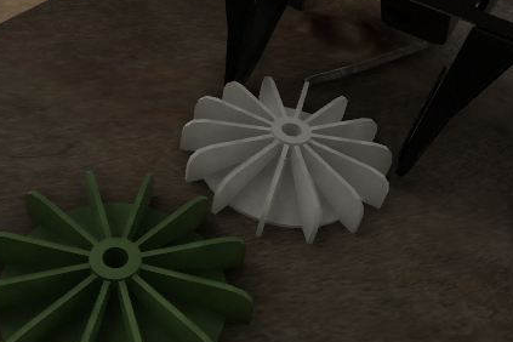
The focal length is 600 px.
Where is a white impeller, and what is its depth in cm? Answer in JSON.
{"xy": [289, 181], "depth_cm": 28.7}
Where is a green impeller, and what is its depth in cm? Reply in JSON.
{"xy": [79, 273], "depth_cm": 22.7}
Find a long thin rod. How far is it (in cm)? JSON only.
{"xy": [323, 77], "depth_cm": 35.8}
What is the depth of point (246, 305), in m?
0.230
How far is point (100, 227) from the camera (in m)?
0.250
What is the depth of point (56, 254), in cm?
23.4
